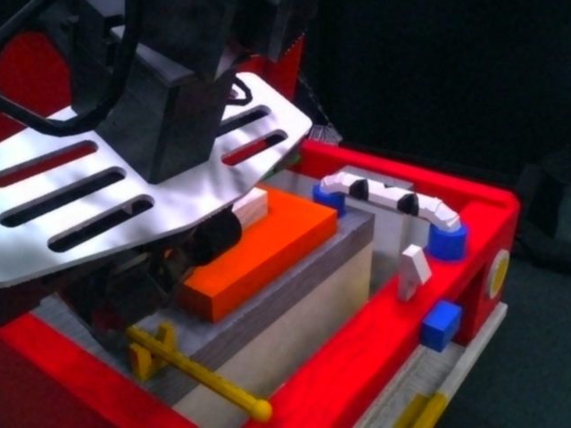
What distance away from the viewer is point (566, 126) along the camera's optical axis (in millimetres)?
876

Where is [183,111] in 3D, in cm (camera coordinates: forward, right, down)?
(17.5, -3.2, -3.2)

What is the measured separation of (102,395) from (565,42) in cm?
80.9

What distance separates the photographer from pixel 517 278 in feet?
2.170

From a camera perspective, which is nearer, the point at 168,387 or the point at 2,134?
the point at 168,387

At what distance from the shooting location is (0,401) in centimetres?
32.5

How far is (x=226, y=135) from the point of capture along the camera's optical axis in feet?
0.739

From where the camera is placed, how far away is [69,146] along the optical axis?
0.193m

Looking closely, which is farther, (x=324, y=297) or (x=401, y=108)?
(x=401, y=108)

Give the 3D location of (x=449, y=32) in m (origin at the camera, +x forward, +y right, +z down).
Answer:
(0.838, 0.244, -0.271)

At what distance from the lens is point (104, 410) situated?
23.9cm

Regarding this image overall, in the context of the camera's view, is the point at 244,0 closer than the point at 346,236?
Yes

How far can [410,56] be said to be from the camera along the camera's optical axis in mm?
883

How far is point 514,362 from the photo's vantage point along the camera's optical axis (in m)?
0.538

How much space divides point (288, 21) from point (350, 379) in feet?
0.562

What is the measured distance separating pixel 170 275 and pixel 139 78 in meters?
0.119

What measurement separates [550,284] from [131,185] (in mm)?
591
